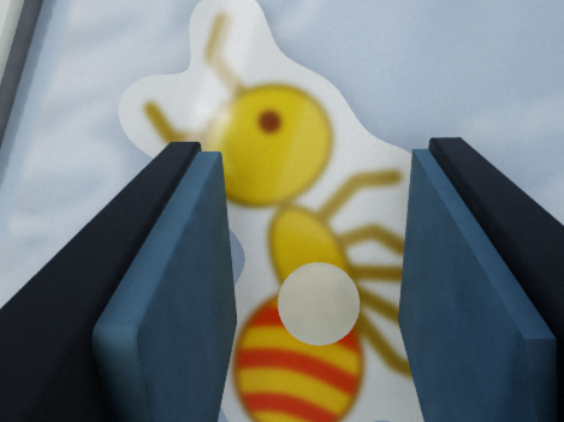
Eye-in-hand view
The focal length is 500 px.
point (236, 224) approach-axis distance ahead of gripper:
0.008 meters.
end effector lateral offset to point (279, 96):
Left: 0.006 meters.
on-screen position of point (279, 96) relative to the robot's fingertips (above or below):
Above.
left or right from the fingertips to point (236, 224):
Left.
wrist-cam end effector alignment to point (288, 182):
Left: 0.004 meters; up: 0.005 meters.
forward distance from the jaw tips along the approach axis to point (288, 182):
0.010 meters.
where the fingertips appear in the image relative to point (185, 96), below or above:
Below.
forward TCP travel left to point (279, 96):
0.015 meters.
